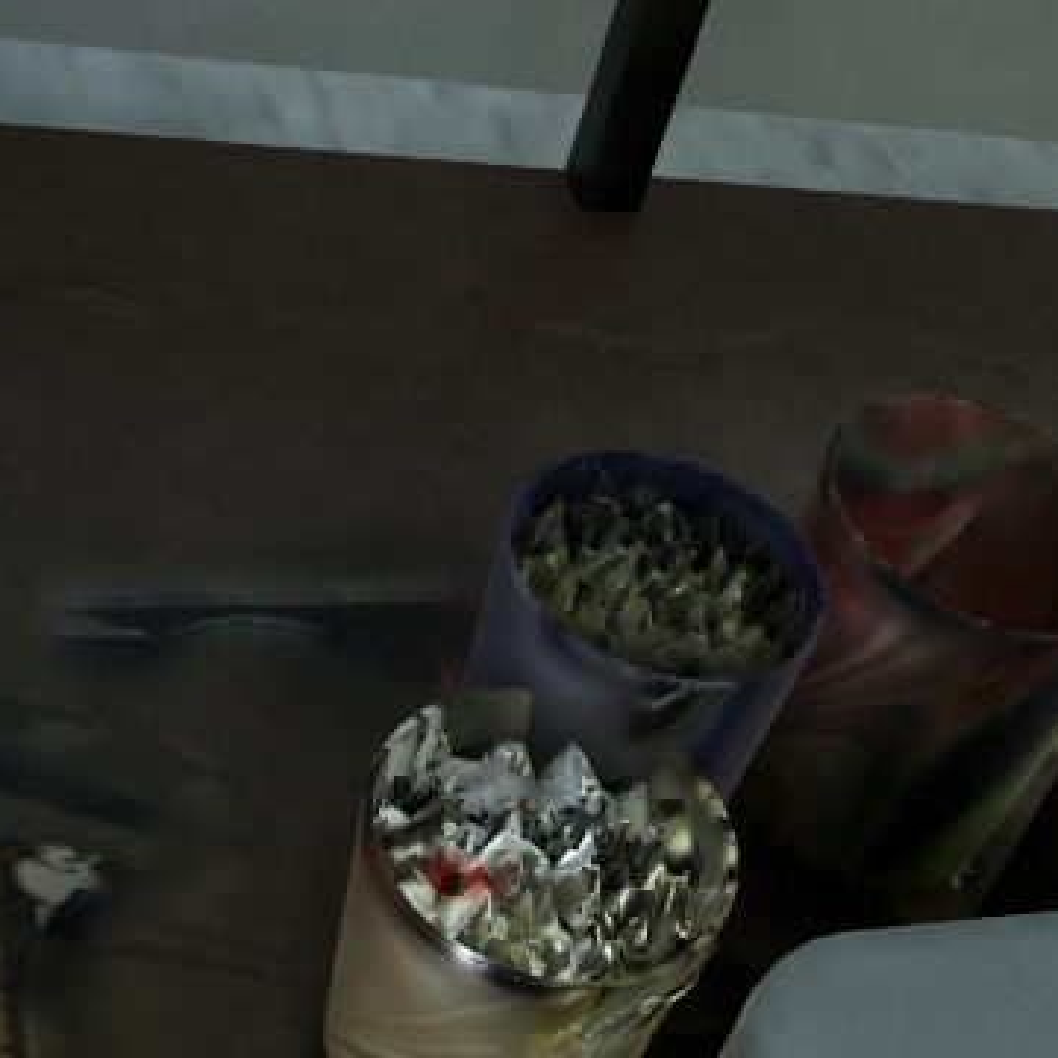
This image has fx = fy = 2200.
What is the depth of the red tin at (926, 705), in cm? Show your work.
Real size ≈ 25.4 cm
Edges: (863, 889), (1026, 420)
Size in pixels = √((1026 − 863)² + (889 − 420)²) = 497 px
Depth = focal length × real size / size in pixels = 2200 × 25.4 / 497 = 112.4 cm
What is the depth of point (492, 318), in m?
1.390
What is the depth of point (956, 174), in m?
1.937
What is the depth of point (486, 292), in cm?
140.9
